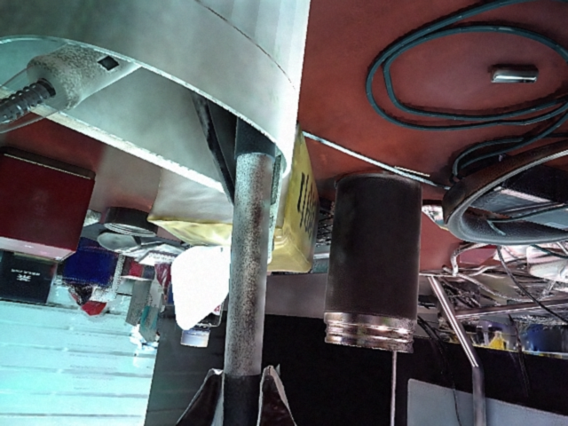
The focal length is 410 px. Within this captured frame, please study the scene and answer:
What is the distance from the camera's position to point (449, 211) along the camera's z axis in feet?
1.089

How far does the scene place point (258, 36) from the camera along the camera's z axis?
0.345ft

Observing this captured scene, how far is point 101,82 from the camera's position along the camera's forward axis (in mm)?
84

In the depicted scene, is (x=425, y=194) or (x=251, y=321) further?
(x=425, y=194)

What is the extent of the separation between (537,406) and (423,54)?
798 mm

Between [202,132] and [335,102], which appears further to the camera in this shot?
[335,102]

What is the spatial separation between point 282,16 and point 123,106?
5.3 cm

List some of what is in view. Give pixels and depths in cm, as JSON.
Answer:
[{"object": "black thermos", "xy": [379, 223], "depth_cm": 34.6}, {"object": "dark grey headphones", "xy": [491, 176], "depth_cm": 29.5}, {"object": "pen", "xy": [239, 327], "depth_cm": 9.9}]

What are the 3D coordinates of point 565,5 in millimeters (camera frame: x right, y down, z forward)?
(119, -88, 174)

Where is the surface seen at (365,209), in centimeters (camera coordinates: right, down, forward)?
(7.0, -0.3, 35.4)

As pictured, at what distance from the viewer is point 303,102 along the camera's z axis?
10.75 inches

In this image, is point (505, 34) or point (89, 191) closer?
point (505, 34)

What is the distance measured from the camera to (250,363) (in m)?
0.098

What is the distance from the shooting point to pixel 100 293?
1.031m

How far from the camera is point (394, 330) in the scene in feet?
1.070

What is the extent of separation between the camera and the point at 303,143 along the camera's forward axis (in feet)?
1.005

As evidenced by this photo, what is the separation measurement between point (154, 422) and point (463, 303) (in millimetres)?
660

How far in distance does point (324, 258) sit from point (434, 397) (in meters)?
0.467
